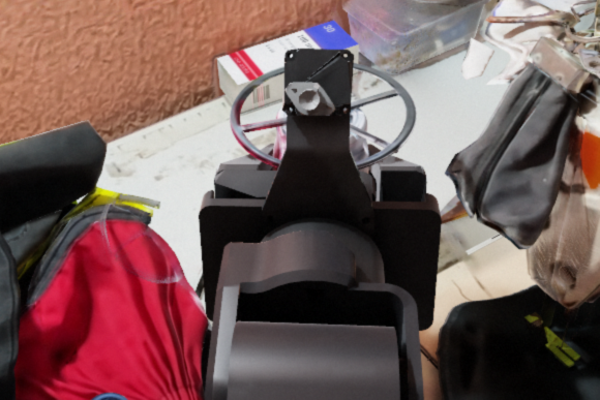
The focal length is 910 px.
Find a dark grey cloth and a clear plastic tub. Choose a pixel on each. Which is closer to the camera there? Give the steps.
Dark grey cloth: pixel (520, 177), depth ~ 44.3 cm
Clear plastic tub: pixel (399, 50), depth ~ 75.4 cm
Comparison: 44.3 < 75.4
Answer: dark grey cloth
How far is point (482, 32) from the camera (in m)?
0.485
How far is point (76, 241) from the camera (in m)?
0.513
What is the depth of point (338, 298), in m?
0.341
